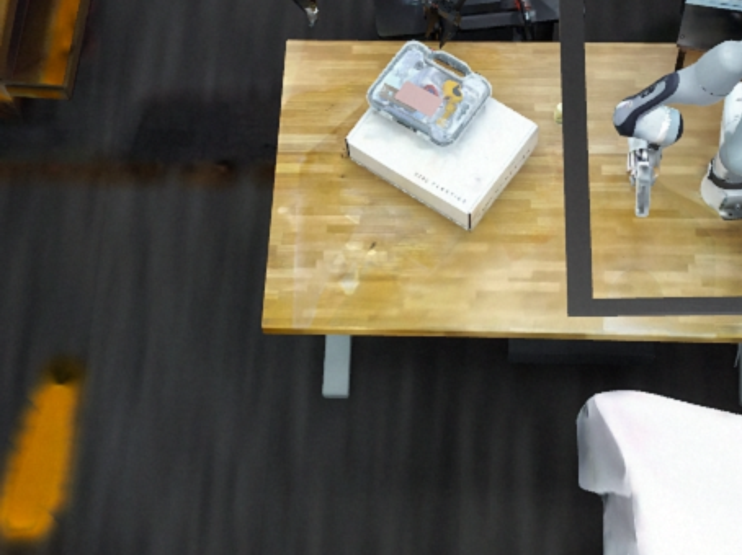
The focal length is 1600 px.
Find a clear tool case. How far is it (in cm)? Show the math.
Pixel: (445, 110)
Opposite edges: (389, 63), (469, 123)
Span in the image = sqrt((469 - 389)^2 + (123 - 63)^2) = 100 px
Real span: about 28.1 cm
Distance = focal length * real span / span in the image = 1600 * 28.1 / 100 = 449.6 cm
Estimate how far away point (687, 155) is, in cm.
444.3
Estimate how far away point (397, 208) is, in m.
4.423
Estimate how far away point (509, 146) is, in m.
4.354
